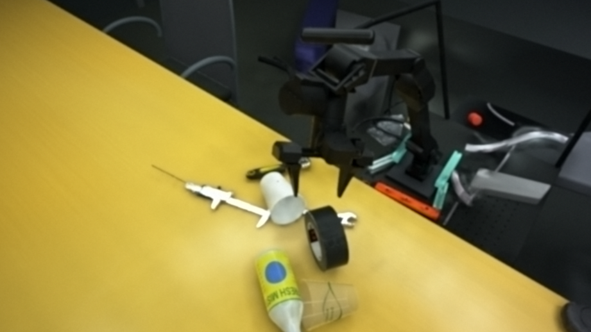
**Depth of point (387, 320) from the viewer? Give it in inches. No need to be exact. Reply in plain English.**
It's roughly 28 in from the lens.

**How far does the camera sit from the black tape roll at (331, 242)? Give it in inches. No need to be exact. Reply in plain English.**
Around 28 in.

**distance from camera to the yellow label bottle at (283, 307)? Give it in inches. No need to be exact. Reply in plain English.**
Depth: 27 in.

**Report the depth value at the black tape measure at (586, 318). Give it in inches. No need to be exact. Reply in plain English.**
Roughly 27 in.

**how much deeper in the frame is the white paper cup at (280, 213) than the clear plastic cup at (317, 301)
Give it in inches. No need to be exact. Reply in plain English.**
Looks like 9 in.

